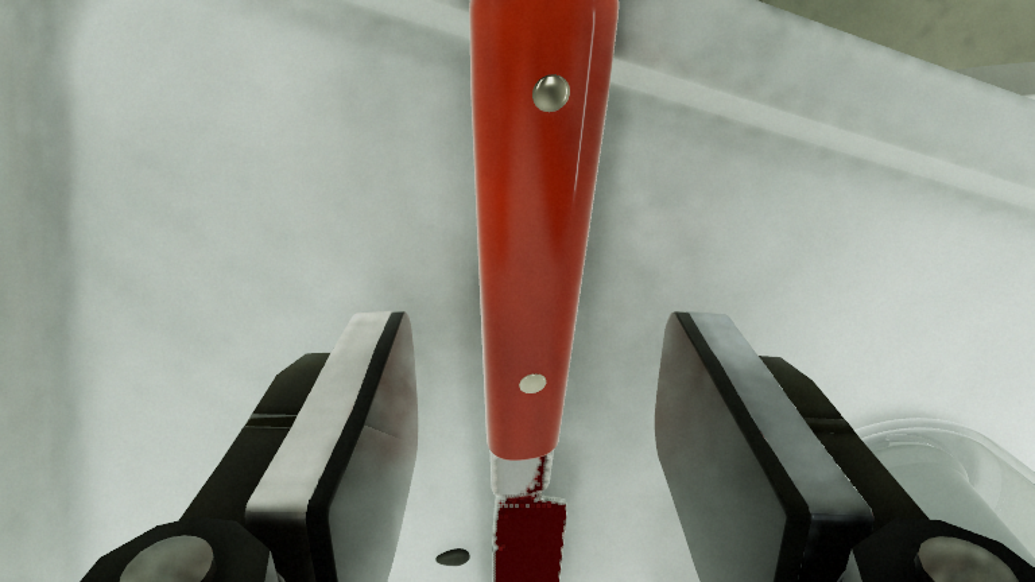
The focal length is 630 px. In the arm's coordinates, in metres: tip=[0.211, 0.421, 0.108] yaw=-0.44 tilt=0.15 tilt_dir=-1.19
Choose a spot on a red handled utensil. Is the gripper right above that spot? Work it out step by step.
Red handled utensil: at (535, 198)
Where the gripper would land: (525, 320)
Error right in the picture ≈ 0.001 m
Error up in the picture ≈ 0.021 m
Picture right, in the arm's axes = (cos(yaw), sin(yaw)) = (cos(-0.44), sin(-0.44)) = (0.905, -0.426)
Picture up, in the arm's axes = (-sin(yaw), cos(yaw)) = (0.426, 0.905)
Move = error right · picture right + error up · picture up = 0.001 · (0.905, -0.426) + 0.021 · (0.426, 0.905) = (0.010, 0.019) m
Target = tip + move = (0.211, 0.421) + (0.010, 0.019) = (0.221, 0.440) m
Length of the move = √(0.010² + 0.019²) = 0.021 m
Lined up (within 0.02 m)? 0.021 ≥ 0.02, so no
